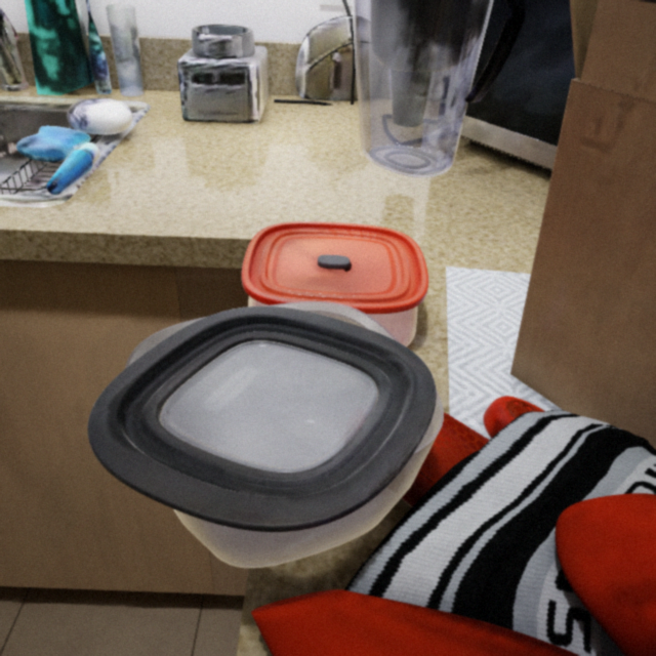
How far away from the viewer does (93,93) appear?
1199mm

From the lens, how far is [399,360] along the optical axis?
38.4cm

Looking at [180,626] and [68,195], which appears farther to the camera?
[180,626]

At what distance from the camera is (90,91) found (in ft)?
3.969

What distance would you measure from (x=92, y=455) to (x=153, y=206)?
1.392 feet

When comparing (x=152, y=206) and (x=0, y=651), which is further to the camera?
(x=0, y=651)

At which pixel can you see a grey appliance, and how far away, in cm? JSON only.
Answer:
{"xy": [234, 84], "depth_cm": 103.3}

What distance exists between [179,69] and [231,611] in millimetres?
1005

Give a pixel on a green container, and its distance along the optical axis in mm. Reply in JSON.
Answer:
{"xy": [67, 55], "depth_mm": 1146}

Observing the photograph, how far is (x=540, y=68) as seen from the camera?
2.774 feet

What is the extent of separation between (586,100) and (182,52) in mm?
990

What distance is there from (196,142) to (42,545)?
744 millimetres

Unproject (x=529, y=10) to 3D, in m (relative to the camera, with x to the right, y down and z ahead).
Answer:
(0.266, -0.418, 0.833)

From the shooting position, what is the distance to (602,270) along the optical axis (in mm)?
417

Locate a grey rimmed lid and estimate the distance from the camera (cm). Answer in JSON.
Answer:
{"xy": [240, 375], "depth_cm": 37.9}

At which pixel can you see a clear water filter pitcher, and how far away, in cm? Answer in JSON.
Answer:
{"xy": [419, 139], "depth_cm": 84.7}

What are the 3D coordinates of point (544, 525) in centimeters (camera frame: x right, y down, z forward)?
(11.1, 10.1, 32.4)

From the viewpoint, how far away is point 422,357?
0.549 metres

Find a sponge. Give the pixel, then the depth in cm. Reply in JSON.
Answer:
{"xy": [49, 151], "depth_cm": 88.4}

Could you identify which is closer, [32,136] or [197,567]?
[32,136]

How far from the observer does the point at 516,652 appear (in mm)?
269

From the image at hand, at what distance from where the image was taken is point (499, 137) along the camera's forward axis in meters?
0.934
